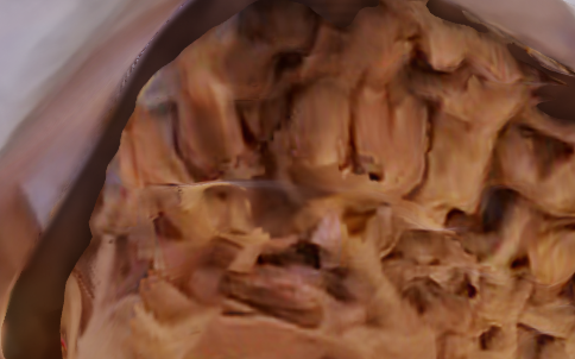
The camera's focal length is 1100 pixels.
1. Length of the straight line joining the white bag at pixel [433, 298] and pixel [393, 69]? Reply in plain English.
Around 100 mm, point to point.
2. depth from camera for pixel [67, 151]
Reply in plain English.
Roughly 464 mm from the viewpoint.
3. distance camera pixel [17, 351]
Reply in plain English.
468 mm or so.
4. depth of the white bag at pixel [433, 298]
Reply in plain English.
The white bag at pixel [433, 298] sits about 465 mm away.
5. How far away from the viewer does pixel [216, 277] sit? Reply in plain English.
That's 480 mm.
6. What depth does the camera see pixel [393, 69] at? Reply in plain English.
Around 471 mm.
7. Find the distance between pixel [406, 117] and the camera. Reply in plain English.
Somewhere near 463 mm.
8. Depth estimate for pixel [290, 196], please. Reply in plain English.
Roughly 456 mm from the viewpoint.
